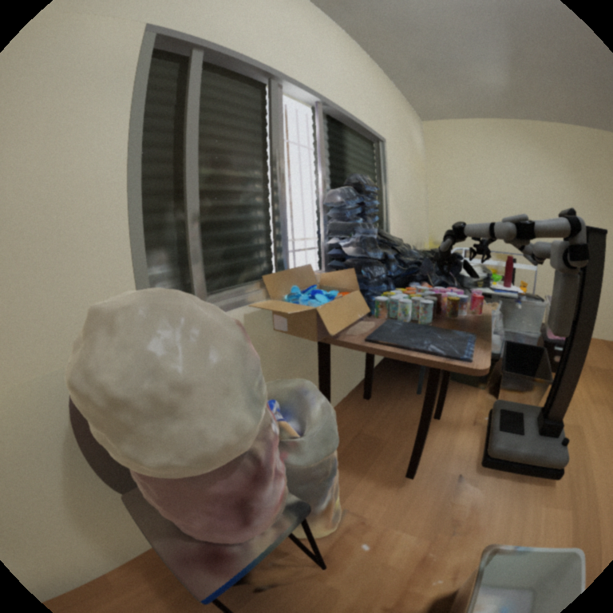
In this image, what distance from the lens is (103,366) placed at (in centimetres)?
30.3

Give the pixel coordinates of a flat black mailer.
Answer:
(428,345)

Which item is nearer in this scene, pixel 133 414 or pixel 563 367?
pixel 133 414

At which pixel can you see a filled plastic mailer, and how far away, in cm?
(350, 198), 133.9 cm

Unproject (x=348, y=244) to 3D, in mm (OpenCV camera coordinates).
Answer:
(197, -290, 1254)

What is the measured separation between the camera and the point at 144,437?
1.041 feet

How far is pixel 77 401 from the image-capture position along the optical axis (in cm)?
29.8

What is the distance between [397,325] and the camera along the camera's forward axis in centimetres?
109.3

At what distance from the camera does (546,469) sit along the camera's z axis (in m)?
0.793

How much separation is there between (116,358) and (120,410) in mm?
73

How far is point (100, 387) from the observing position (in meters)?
0.291

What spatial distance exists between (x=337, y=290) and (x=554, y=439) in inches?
55.58

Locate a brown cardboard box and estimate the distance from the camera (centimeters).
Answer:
[343, 310], 106.6 centimeters

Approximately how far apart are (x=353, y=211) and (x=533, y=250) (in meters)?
0.970

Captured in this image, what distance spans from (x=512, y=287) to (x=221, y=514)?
2.633 meters

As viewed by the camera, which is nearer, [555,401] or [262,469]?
[262,469]

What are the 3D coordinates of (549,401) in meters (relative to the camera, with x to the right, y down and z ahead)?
(1.229, 0.478, 0.940)

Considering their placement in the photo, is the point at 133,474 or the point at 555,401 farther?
the point at 555,401

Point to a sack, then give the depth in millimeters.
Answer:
(125,377), 302 millimeters

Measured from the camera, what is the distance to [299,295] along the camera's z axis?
1.089 meters

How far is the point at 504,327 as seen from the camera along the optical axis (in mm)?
2096
